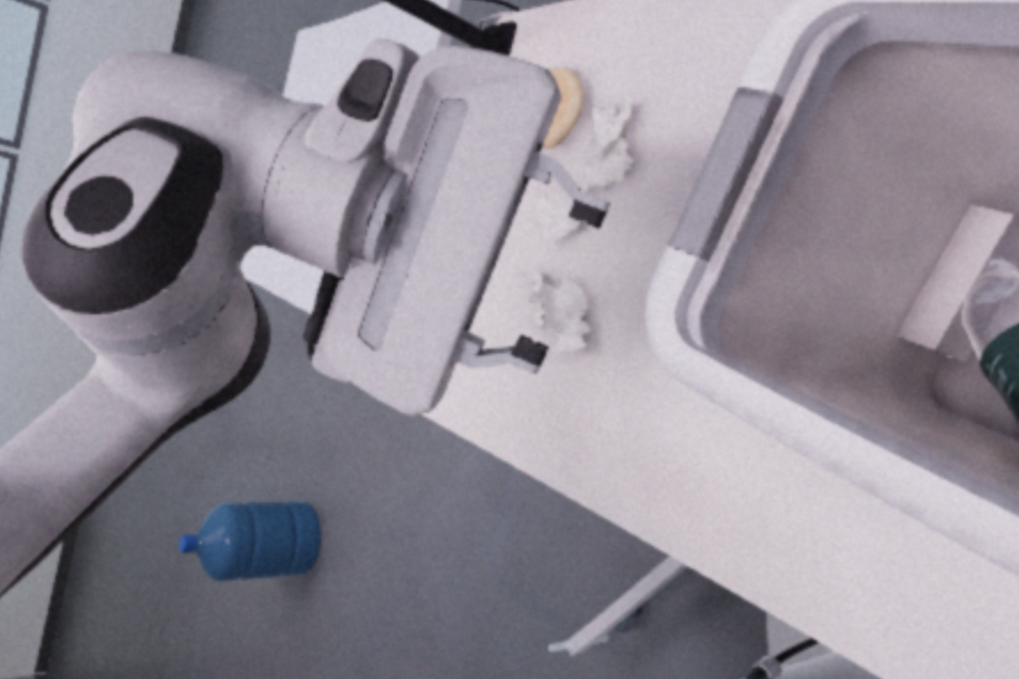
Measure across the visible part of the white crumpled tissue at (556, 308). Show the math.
Actual span ≈ 7.3 cm
Endpoints: (528, 315), (585, 302)
Span in the image = √((585 − 528)² + (315 − 302)²) = 58 px
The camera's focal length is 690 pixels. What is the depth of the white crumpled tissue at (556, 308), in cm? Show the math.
Distance from the camera = focal length × actual span ÷ span in the image = 690 × 7.3 ÷ 58 = 86.8 cm
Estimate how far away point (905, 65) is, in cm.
32.6
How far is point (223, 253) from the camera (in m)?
0.36
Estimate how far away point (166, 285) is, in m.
0.33
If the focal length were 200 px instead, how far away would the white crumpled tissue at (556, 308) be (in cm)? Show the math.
Distance from the camera = focal length × actual span ÷ span in the image = 200 × 7.3 ÷ 58 = 25.2 cm
